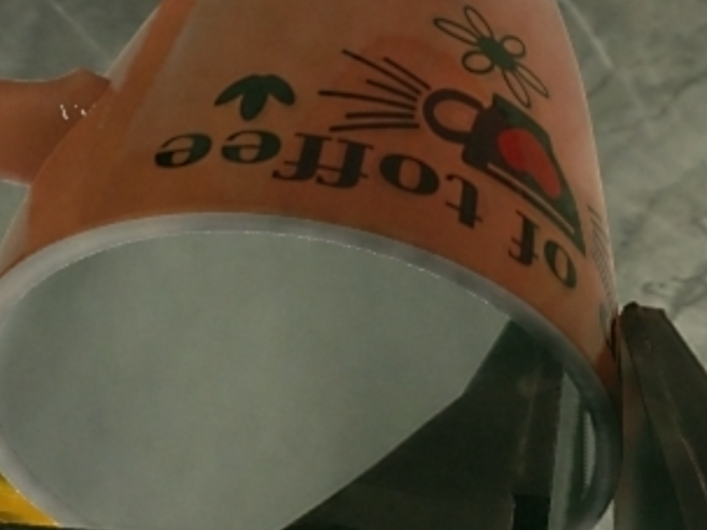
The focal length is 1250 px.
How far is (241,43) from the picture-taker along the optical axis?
129 millimetres

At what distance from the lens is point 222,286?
18.1 cm

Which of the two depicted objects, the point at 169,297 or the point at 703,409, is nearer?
the point at 703,409

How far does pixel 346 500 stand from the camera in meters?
0.086

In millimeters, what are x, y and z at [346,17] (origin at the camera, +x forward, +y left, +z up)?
(132, 1, 25)

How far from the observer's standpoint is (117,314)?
16.5 centimetres

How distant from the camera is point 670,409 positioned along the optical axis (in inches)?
4.24

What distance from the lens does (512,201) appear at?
120mm

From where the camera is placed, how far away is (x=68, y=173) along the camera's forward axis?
124 mm

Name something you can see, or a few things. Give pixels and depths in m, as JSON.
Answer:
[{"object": "orange-brown mug", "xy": [306, 272], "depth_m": 0.189}]

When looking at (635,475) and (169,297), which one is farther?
(169,297)

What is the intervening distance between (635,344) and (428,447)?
0.040 metres

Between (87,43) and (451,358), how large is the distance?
91 millimetres

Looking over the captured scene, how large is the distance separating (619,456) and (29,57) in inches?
5.56

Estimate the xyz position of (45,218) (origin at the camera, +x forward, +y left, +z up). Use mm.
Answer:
(121, 28, 4)

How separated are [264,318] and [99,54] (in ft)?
0.225

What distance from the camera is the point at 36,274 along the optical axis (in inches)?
4.67
